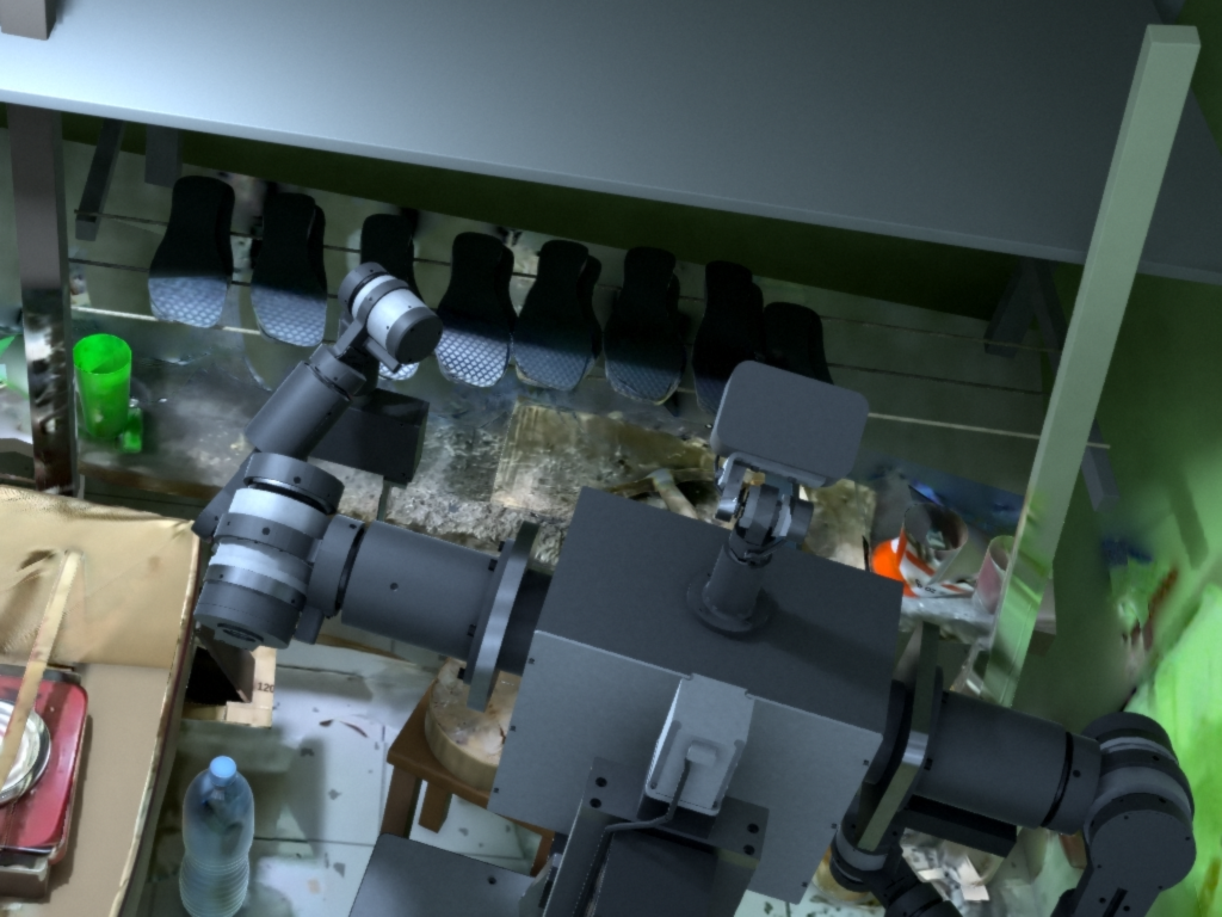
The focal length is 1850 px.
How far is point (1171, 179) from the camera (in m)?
2.034
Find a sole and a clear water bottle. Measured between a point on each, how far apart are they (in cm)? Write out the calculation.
Sole: pixel (281, 254), depth ≈ 216.9 cm
Clear water bottle: pixel (216, 848), depth ≈ 226.7 cm
Offset in the image plane ≈ 72.3 cm
Depth offset = 226.7 - 216.9 = 9.8 cm
Distance = √(offset in the image plane² + depth offset²) = √(72.3² + 9.8²) = 73.0 cm
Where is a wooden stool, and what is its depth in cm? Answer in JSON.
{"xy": [403, 786], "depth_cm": 226.5}
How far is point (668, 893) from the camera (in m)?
1.354
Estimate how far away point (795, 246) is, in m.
2.975
